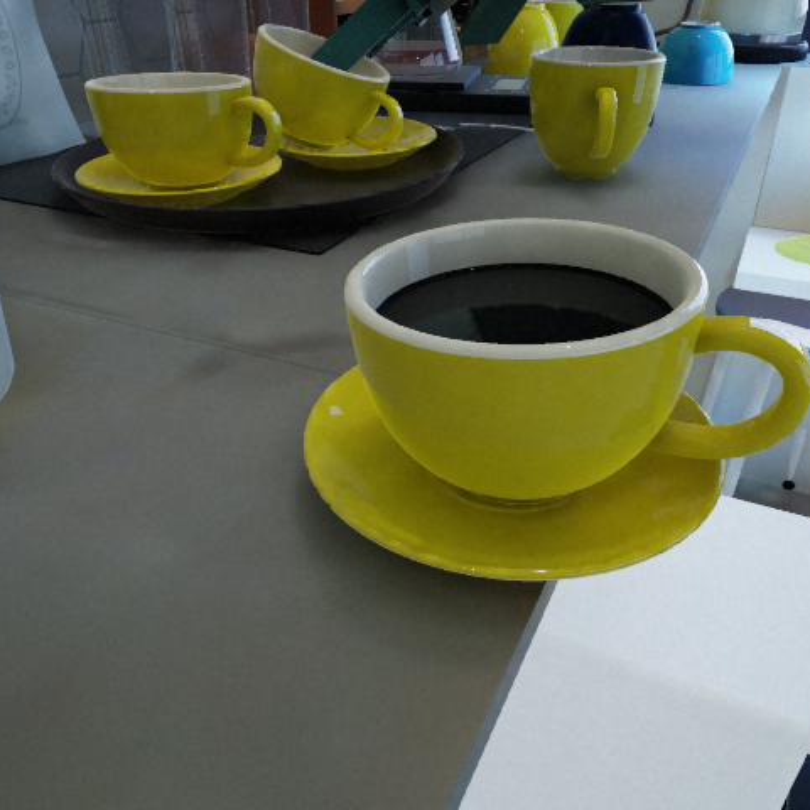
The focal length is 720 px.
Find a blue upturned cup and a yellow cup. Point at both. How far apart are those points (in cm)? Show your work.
Blue upturned cup: pixel (711, 58), depth ≈ 82.8 cm
Yellow cup: pixel (323, 108), depth ≈ 48.2 cm
Gap across the image ≈ 44.5 cm
Depth gap = 82.8 − 48.2 = 34.6 cm
Total distance = √(gap across the image² + depth gap²) = √(44.5² + 34.6²) = 56.4 cm
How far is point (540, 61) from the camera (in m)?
0.474
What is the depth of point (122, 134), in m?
0.406
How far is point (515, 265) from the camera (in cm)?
23.4
